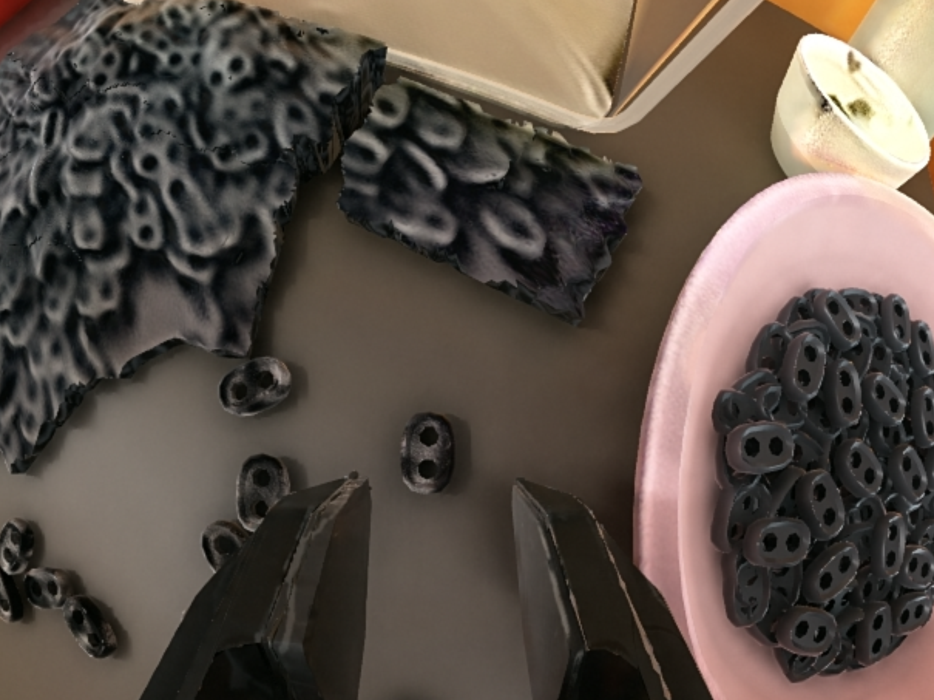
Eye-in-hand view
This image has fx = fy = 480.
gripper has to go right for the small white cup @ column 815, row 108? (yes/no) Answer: Yes.
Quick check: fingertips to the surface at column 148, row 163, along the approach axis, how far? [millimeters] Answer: 63 millimeters.
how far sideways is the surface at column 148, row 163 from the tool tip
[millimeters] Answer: Left by 101 millimeters.
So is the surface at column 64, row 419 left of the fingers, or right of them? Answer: Left.
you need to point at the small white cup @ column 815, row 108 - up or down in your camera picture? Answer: Up.
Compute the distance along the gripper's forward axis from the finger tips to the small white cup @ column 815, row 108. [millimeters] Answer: 56 millimeters.
